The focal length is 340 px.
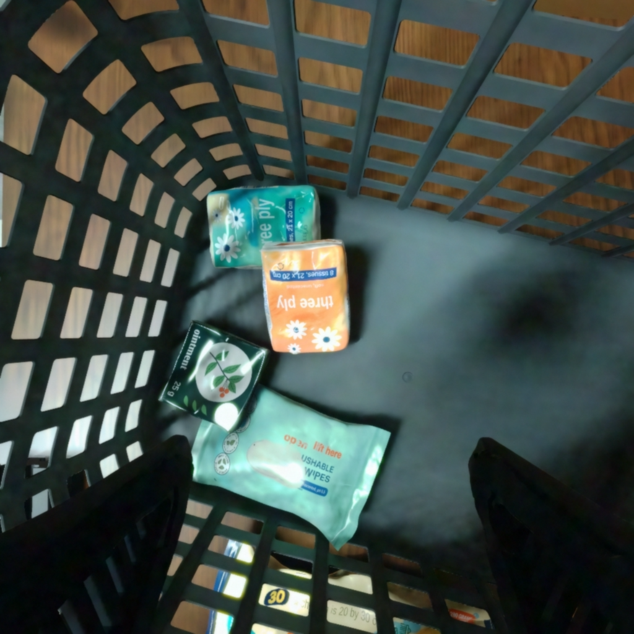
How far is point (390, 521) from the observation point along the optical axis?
251mm

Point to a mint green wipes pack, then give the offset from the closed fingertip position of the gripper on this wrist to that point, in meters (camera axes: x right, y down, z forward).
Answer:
[329, 470], offset (0.005, 0.062, 0.132)

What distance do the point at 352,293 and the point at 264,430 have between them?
116 mm

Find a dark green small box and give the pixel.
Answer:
(226,379)

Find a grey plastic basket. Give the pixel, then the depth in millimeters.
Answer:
(534,343), 251 millimeters

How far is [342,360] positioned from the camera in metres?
0.26

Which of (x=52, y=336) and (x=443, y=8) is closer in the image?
(x=443, y=8)

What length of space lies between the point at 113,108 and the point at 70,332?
8.27 inches

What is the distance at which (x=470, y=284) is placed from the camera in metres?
0.25

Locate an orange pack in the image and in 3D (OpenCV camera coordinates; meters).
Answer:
[300,312], at (-0.011, -0.003, 0.222)

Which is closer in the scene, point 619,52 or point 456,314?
point 619,52

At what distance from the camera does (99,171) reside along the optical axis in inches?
6.27

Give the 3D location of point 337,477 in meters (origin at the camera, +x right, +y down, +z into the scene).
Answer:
(0.013, 0.104, 0.223)

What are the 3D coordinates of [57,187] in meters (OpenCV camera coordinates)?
(-0.107, -0.053, 0.141)

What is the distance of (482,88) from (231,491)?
276 millimetres

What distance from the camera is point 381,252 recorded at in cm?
25.6

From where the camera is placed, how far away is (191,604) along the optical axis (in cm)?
28.2

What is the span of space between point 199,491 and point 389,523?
0.14 meters

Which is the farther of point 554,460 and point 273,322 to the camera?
point 554,460

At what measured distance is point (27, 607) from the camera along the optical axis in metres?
0.04

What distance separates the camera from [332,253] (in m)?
0.20
